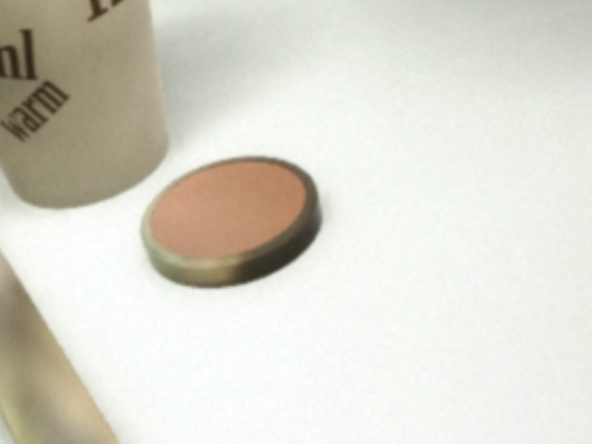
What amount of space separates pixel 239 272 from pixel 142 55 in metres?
0.09

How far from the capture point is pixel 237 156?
0.44 m

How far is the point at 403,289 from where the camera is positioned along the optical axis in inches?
14.41

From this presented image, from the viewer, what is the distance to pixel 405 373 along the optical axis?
0.34 metres

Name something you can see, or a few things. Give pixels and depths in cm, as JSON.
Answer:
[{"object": "small round disc", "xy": [241, 219], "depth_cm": 39.4}]

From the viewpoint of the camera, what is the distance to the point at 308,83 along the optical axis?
0.47 meters

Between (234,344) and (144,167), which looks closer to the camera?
(234,344)

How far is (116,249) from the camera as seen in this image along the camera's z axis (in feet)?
1.34

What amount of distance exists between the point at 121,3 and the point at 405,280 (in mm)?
124

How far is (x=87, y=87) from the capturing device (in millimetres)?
405

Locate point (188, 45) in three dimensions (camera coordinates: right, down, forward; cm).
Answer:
(-4.3, -7.0, 51.1)

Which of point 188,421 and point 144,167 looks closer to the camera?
point 188,421

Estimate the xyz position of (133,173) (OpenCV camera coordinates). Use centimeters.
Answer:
(-5.5, -1.6, 43.4)

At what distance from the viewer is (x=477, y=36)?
18.52 inches

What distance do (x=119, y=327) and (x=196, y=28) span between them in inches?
7.11

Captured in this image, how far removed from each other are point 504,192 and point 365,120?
6.7 cm

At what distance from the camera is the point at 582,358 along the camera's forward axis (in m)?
0.33
